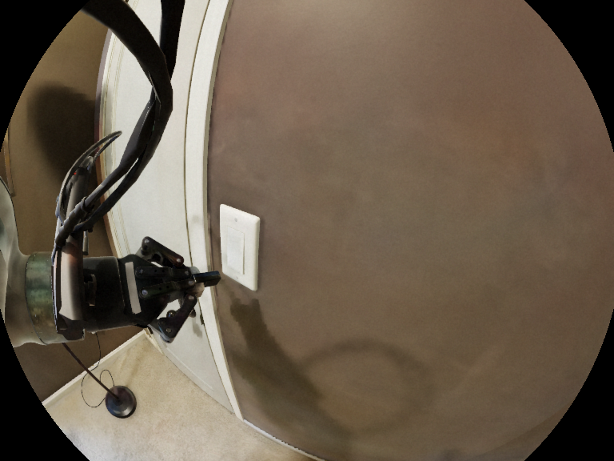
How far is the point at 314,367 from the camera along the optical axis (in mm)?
327

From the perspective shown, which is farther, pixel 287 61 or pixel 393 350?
pixel 393 350

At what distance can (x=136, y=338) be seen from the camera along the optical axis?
102.9 cm

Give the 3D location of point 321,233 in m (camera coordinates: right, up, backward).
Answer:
(0.016, -0.003, -0.232)

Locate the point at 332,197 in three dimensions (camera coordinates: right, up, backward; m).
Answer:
(0.026, 0.033, -0.213)

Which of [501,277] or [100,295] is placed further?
[501,277]

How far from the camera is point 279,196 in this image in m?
0.240

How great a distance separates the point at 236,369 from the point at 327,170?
1.849 ft

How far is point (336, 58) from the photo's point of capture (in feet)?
0.525

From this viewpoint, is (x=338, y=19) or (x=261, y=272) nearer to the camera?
(x=338, y=19)

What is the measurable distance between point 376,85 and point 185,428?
145.8 cm

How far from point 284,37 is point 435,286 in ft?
1.014

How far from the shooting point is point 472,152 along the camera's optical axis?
140 mm

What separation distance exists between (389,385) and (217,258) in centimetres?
34.7

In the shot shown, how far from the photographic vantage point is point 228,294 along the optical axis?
35.8 centimetres

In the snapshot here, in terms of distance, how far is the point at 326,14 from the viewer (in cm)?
14.2

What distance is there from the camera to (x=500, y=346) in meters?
0.169
